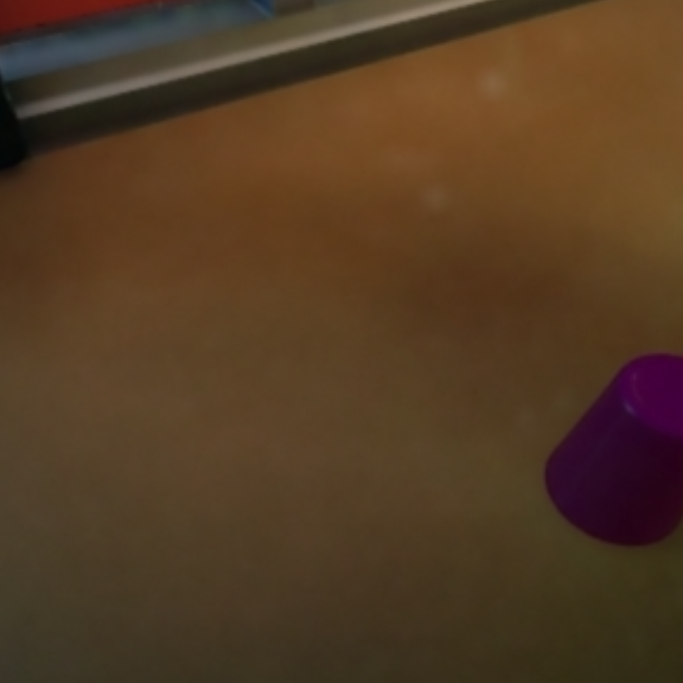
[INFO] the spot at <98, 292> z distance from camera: 487mm
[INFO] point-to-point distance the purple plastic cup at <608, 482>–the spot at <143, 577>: 247mm
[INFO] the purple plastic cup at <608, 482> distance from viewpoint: 333mm
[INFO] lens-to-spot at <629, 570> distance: 340mm
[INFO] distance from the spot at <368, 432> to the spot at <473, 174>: 310mm
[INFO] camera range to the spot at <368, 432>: 401mm
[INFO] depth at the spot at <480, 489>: 374mm
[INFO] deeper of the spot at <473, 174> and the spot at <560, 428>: The spot at <473, 174>
